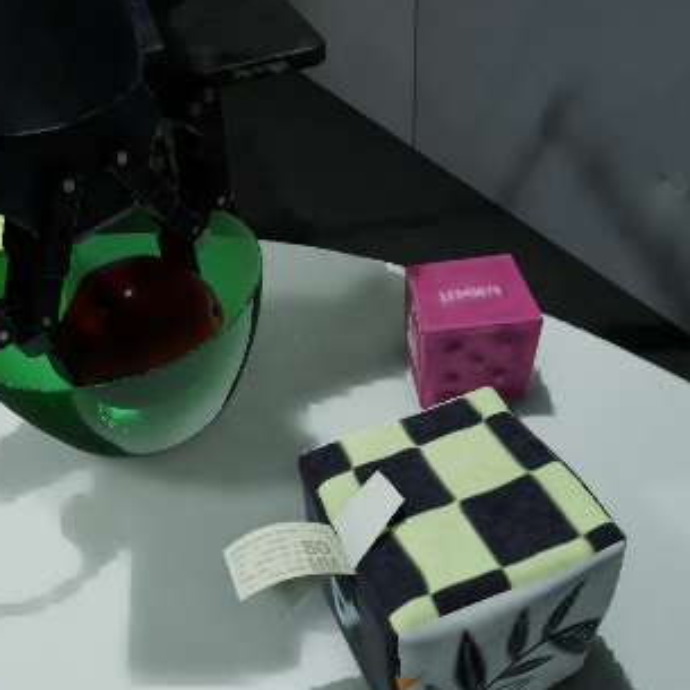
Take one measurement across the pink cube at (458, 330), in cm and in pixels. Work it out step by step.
Physical size ~ 6.9 cm
Endpoints: (405, 335), (542, 323)
Apparent size = sqrt((542 - 405)**2 + (335 - 323)**2) = 138 px
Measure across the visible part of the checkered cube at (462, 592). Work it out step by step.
Physical size ~ 11.2 cm
Endpoints: (319, 445), (552, 685)
Apparent size = sqrt((552 - 319)**2 + (685 - 445)**2) = 334 px
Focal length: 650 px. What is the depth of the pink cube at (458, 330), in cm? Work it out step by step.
Depth = focal length * physical size / apparent size = 650 * 6.9 / 138 = 32.5 cm
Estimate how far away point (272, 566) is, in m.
0.20
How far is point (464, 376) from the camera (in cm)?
32.6
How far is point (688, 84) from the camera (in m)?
1.15
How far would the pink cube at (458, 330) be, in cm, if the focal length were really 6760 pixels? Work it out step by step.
Depth = focal length * physical size / apparent size = 6760 * 6.9 / 138 = 338.0 cm
